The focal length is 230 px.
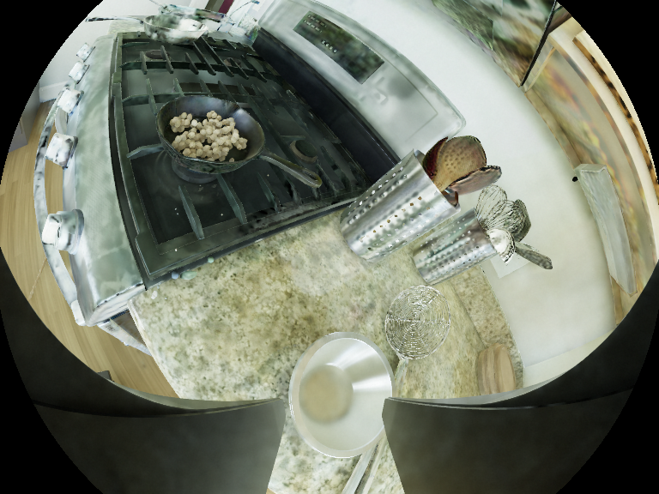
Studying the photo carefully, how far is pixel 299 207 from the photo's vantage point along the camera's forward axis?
1.093 feet

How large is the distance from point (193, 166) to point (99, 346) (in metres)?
1.036

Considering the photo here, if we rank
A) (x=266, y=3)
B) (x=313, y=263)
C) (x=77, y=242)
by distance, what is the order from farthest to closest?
1. (x=266, y=3)
2. (x=313, y=263)
3. (x=77, y=242)

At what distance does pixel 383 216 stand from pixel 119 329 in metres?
0.415

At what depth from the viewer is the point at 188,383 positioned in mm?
161

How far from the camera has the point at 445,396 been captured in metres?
0.362

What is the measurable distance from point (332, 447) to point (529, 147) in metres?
0.693

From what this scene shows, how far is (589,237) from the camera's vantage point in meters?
0.328

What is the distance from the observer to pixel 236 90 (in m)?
0.422

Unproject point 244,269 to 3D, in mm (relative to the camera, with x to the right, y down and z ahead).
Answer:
(-100, 27, 259)

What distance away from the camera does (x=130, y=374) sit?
0.613 metres

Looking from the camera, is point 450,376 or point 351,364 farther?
point 450,376

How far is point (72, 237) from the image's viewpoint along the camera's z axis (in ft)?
0.417

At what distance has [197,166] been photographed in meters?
0.223

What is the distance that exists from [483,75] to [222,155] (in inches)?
24.72

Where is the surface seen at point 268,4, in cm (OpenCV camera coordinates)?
(-28.1, -110.9, 60.8)

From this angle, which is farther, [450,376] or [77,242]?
[450,376]

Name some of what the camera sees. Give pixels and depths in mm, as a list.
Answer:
- black stovetop (233, 228): 249 mm
- dish (346, 412): 232 mm
- gas stove (143, 64): 241 mm
- silver utensil holder (361, 232): 367 mm
